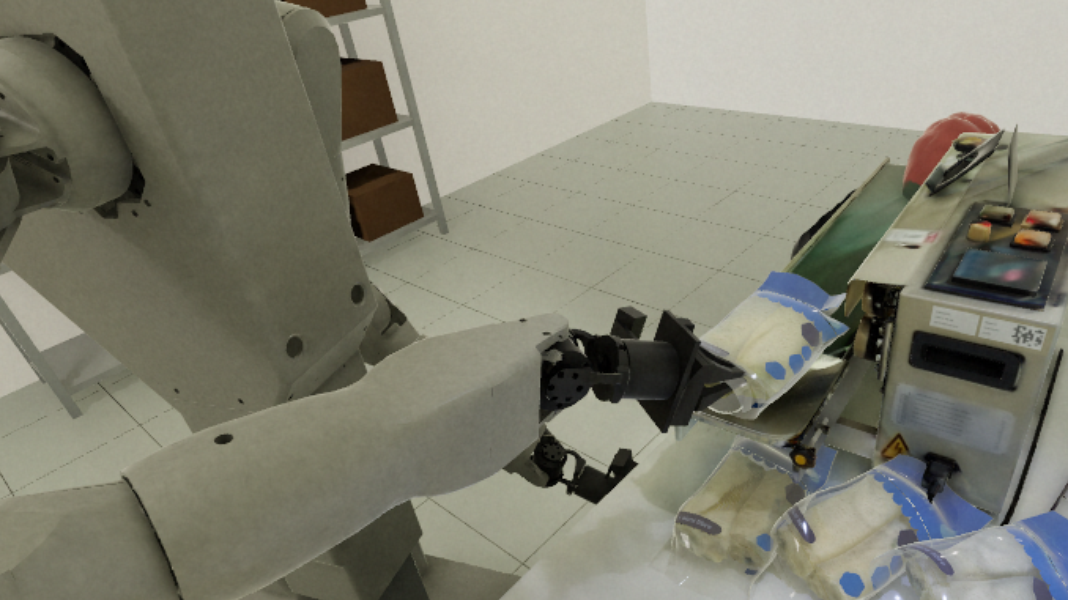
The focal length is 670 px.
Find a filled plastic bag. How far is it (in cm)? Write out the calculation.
Location: (783, 350)
Edges: (736, 307), (801, 377)
Size in pixels = √((801 − 736)² + (377 − 307)²) = 96 px
True size ≈ 11.2 cm
Depth = focal length × true size ÷ size in pixels = 670 × 11.2 ÷ 96 = 78.2 cm
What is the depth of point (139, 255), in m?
0.715
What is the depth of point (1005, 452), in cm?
71.7
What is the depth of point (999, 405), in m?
0.694
